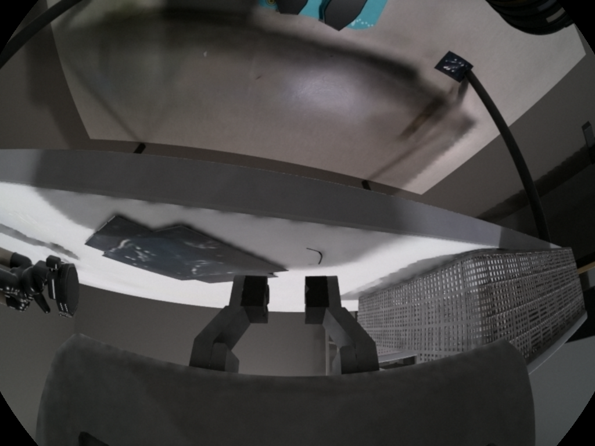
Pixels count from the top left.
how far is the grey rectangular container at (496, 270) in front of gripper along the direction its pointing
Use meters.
0.023 m

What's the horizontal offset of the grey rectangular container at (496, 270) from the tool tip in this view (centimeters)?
18.2 cm to the right

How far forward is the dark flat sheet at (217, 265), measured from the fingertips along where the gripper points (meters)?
0.047 m

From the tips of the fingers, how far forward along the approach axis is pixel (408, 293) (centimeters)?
6.5 cm

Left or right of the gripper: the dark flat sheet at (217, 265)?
left

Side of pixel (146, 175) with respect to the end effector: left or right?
left

